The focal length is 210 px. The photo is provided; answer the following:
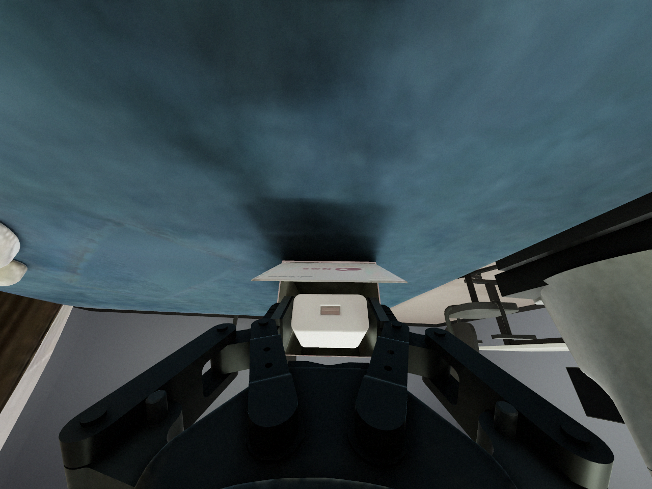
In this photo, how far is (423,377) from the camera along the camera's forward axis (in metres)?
0.102

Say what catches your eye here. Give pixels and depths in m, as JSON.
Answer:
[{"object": "white charger plug", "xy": [342, 319], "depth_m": 0.140}]

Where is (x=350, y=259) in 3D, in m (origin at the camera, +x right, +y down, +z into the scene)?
(0.026, 0.015, 0.225)

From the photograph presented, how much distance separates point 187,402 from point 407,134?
5.51 inches

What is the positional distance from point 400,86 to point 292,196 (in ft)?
0.267

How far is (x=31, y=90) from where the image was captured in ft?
0.278

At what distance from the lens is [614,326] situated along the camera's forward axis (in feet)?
0.541

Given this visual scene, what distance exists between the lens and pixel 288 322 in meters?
0.132

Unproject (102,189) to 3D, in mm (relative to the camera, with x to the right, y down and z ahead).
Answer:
(-141, -35, 136)

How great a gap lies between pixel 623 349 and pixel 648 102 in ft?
0.596

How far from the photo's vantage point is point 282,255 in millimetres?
222

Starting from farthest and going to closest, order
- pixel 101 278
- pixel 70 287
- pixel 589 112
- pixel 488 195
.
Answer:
pixel 70 287
pixel 101 278
pixel 488 195
pixel 589 112

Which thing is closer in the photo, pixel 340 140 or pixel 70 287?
pixel 340 140

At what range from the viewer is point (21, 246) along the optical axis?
21.4cm

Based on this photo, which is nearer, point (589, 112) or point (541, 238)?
point (589, 112)

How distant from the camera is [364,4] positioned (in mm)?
62

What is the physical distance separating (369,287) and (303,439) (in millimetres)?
224

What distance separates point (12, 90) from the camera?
0.279 ft
